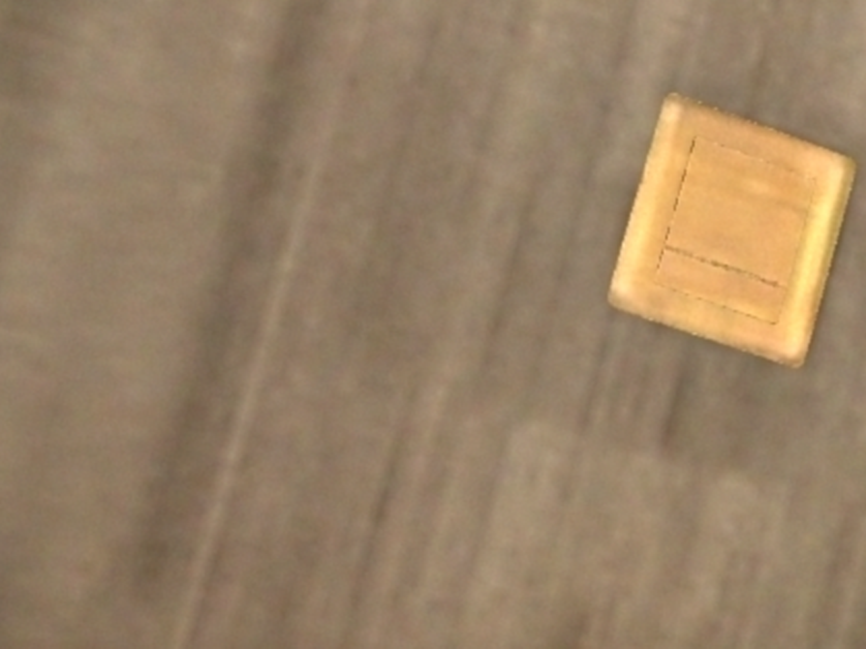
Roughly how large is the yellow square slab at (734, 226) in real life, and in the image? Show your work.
True span ≈ 12.1 cm
Edges: (702, 336), (764, 126)
Apparent span = √((764 - 702)² + (336 - 126)²) = 219 px
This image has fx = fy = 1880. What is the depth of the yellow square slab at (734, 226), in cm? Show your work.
Depth = focal length · true span / apparent span = 1880 · 12.1 / 219 = 103.9 cm
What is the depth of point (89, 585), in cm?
91.1
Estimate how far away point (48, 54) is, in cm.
92.1
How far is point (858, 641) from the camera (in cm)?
103.4
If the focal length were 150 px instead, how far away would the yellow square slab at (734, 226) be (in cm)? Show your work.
Depth = focal length · true span / apparent span = 150 · 12.1 / 219 = 8.3 cm
